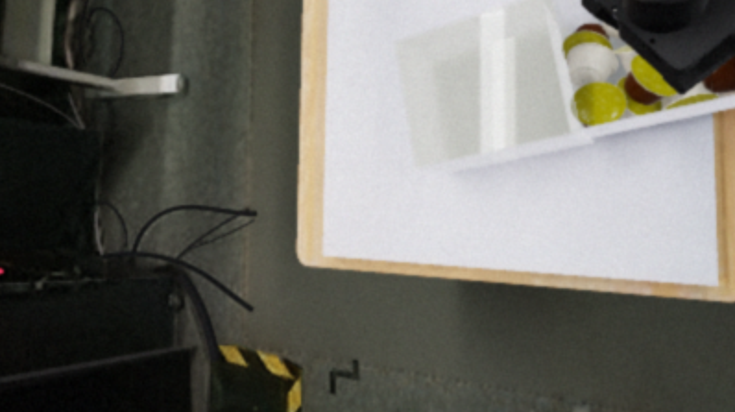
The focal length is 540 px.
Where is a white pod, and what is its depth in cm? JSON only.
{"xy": [580, 58], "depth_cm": 59.6}
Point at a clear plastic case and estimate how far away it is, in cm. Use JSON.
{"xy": [495, 74], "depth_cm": 58.2}
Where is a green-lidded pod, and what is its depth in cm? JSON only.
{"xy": [590, 32], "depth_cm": 59.0}
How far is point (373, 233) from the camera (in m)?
0.758
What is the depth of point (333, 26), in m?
0.815
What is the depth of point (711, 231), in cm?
57.5
